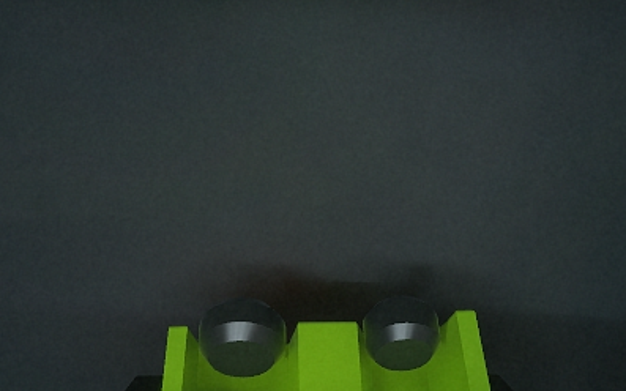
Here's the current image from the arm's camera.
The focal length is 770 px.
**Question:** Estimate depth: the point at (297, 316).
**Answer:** 12.6cm

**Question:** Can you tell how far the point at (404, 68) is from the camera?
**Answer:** 9.0cm

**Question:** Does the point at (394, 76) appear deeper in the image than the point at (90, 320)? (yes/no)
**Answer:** no

